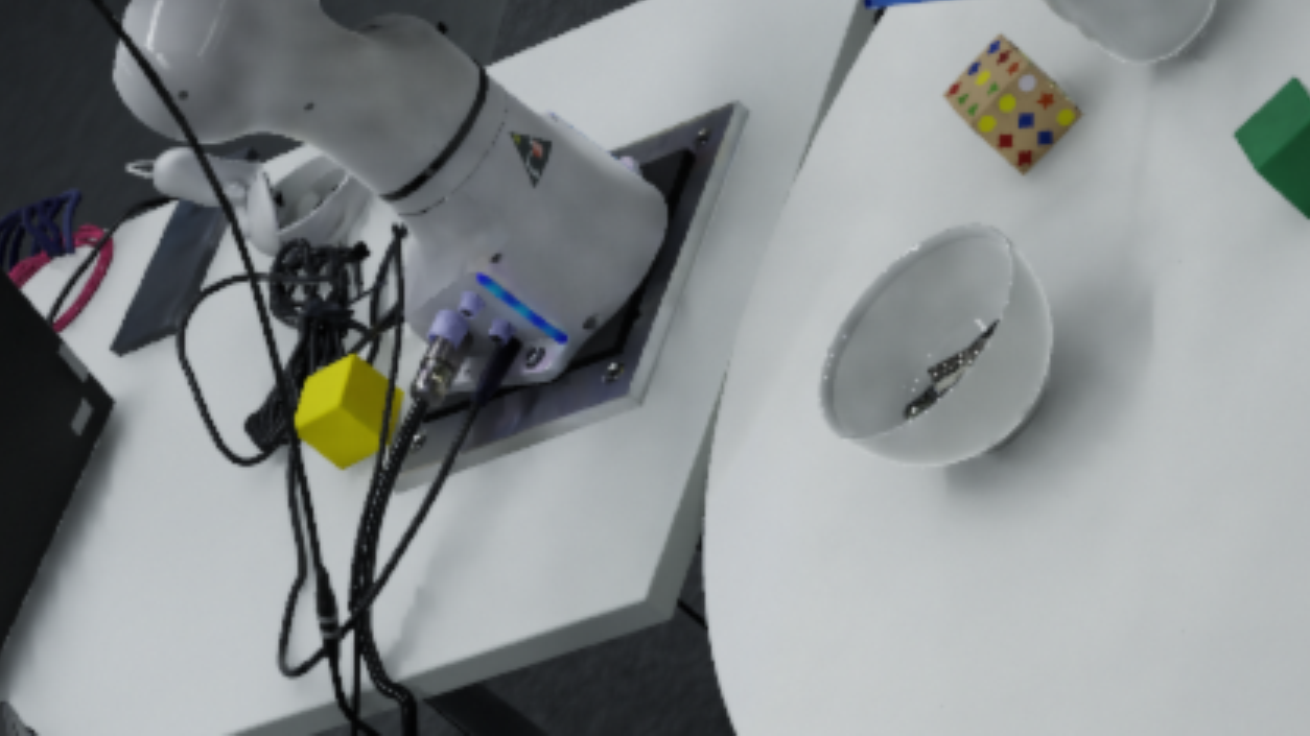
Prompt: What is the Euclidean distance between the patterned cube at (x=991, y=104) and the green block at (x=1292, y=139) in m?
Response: 0.30 meters

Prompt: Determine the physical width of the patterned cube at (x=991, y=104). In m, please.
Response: 0.07 meters

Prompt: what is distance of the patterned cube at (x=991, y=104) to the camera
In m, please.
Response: 3.19 meters

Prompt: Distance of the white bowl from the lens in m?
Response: 3.10 meters

